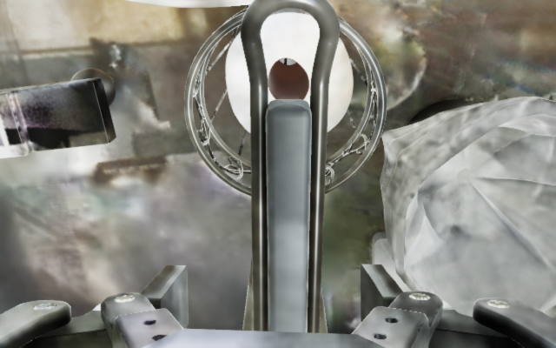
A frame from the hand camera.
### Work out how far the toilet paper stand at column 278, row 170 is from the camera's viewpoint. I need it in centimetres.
15 centimeters

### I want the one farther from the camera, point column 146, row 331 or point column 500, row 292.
point column 500, row 292

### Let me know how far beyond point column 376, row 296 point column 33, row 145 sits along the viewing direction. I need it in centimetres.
51 centimeters

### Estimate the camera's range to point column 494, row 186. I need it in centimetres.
67 centimeters

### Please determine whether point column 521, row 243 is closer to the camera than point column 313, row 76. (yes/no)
no

